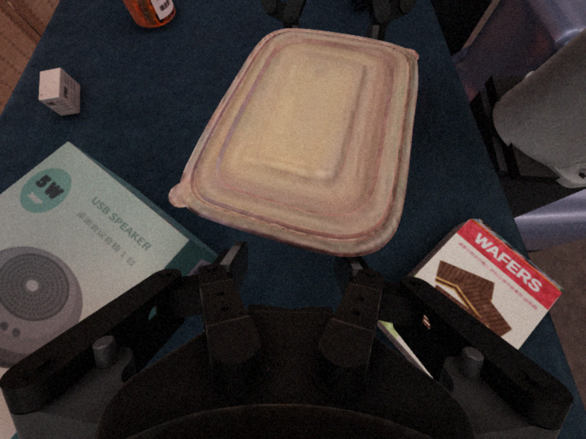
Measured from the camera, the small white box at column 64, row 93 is 33.6cm away.
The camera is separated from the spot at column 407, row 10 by 19.0cm.
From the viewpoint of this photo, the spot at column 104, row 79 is 37.9cm away.
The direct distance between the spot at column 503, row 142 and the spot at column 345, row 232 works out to 34.3cm.
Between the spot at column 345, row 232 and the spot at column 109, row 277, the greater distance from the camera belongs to the spot at column 109, row 277.
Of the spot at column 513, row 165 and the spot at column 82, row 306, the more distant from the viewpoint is the spot at column 513, row 165.
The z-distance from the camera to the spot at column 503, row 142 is 31.8cm.
